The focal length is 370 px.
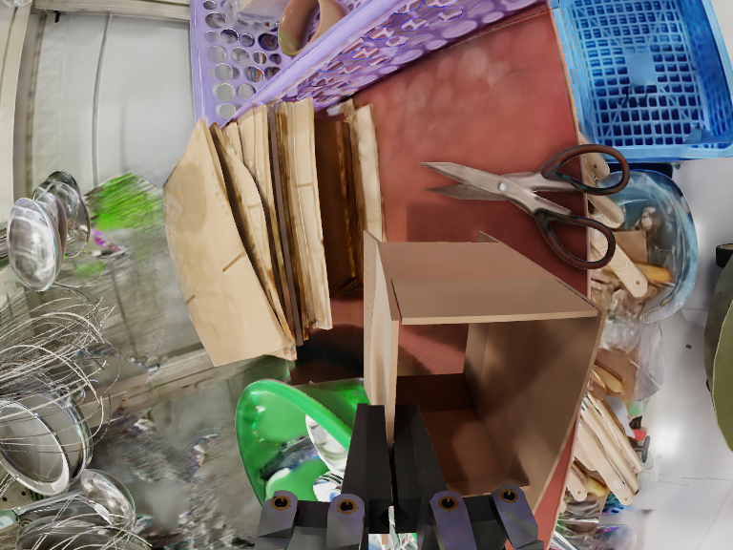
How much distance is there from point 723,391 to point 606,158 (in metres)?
0.515

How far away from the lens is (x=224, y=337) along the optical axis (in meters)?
0.334

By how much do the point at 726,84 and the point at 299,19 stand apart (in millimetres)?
662

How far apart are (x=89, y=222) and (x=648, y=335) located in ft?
2.648

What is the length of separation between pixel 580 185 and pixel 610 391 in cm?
53.5

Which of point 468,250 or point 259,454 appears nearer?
point 468,250

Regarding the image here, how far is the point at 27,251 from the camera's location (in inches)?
6.61

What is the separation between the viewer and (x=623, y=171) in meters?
0.213

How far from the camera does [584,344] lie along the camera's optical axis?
126mm

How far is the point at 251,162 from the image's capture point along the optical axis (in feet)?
0.954

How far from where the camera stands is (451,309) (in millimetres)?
122

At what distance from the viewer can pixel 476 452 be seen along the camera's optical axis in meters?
0.216

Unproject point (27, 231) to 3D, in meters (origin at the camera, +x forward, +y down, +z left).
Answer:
(0.166, -0.029, 0.223)

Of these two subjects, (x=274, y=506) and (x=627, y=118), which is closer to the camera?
(x=274, y=506)

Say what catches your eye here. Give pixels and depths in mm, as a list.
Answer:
- scissors (522, 192): 274 mm
- small brown cardboard box (523, 353): 193 mm
- flat brown sheet (218, 267): 296 mm

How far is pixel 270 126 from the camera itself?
0.975ft

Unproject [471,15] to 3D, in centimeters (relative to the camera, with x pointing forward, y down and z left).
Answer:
(22.7, -20.2, -8.2)

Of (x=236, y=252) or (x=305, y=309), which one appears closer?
(x=236, y=252)
